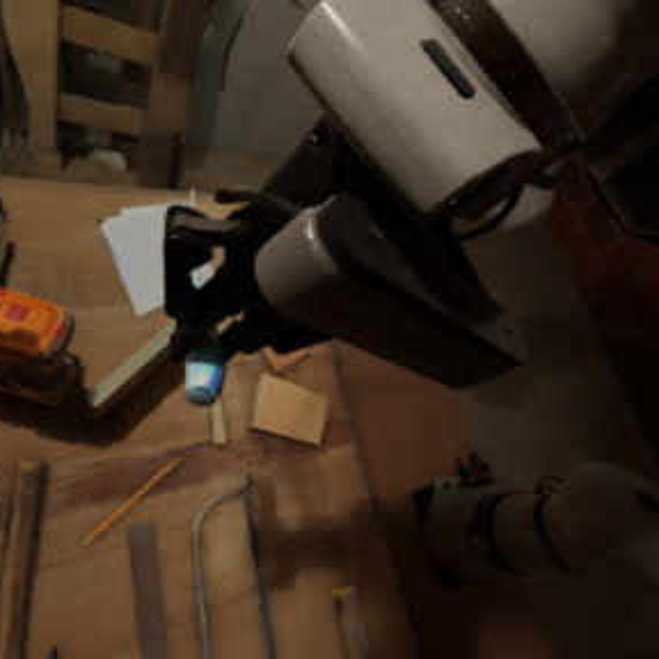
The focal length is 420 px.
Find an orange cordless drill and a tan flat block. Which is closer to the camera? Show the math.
Orange cordless drill: pixel (19, 332), depth ≈ 38.8 cm
Tan flat block: pixel (273, 399), depth ≈ 69.8 cm
Comparison: 38.8 < 69.8
Answer: orange cordless drill
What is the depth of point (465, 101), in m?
0.12
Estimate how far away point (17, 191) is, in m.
0.66
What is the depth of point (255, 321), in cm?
27.5
